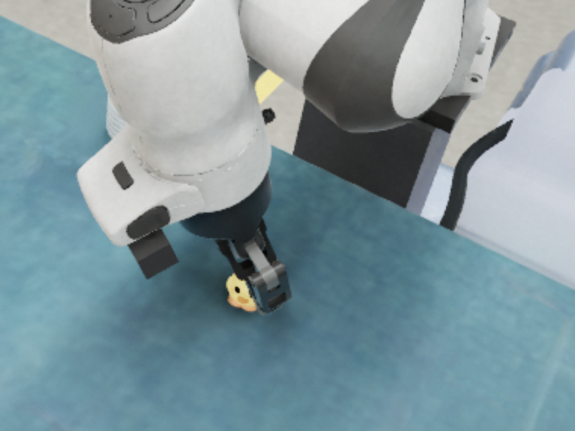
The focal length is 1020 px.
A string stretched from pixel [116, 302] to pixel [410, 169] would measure 38.9 cm.
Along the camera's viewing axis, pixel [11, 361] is 77.5 cm out.
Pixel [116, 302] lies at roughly 82.9 cm from the camera.
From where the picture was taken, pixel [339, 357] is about 83.0 cm away.
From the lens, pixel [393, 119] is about 58.7 cm away.
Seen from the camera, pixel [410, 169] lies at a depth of 108.2 cm.
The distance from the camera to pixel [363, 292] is 88.0 cm.
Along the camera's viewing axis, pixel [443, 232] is 94.4 cm out.
